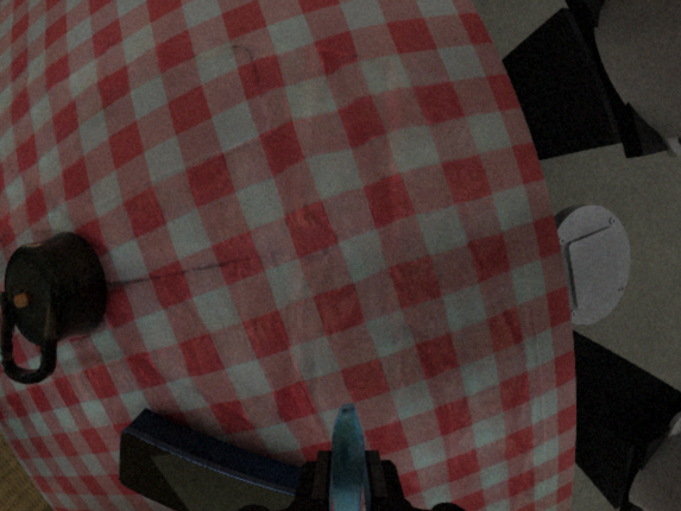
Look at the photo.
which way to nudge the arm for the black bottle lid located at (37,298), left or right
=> Left.
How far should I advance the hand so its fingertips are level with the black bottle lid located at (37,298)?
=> 60 millimeters.
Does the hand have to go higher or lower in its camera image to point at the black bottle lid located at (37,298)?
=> Up.
